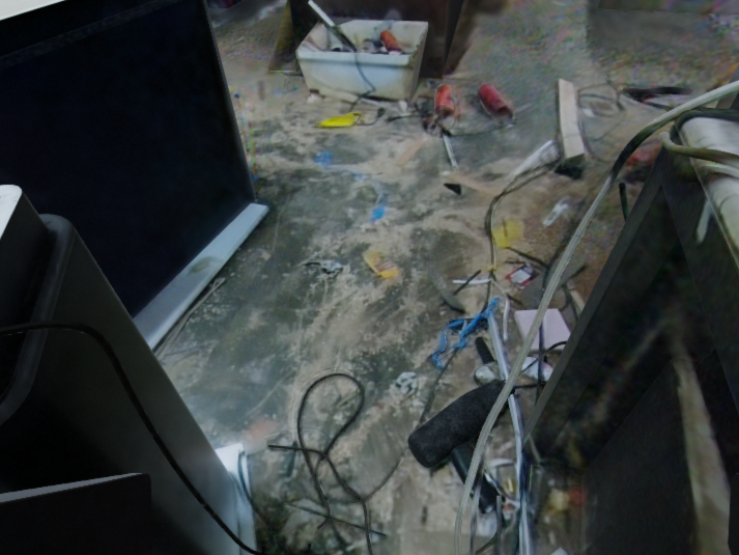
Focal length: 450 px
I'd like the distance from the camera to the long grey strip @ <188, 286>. I'd say 1.236 meters.
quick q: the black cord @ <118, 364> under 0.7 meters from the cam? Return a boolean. True
